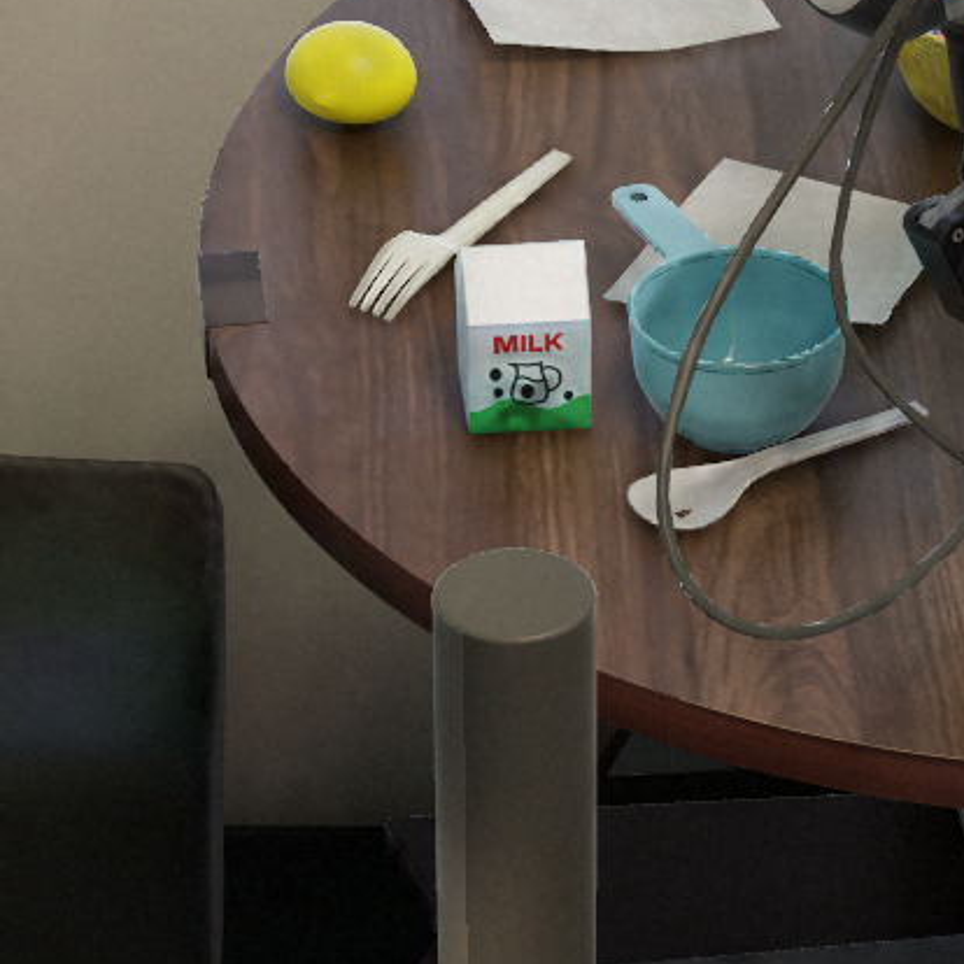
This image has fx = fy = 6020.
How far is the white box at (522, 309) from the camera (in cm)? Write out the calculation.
Real size ≈ 7.9 cm
Opposite edges: (519, 244), (528, 430)
Size in the image = √((528 - 519)² + (430 - 244)²) = 186 px
Distance = focal length × real size / size in the image = 6020 × 7.9 / 186 = 255.7 cm
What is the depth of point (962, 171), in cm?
237.3
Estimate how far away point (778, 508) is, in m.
2.451
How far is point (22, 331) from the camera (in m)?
3.566
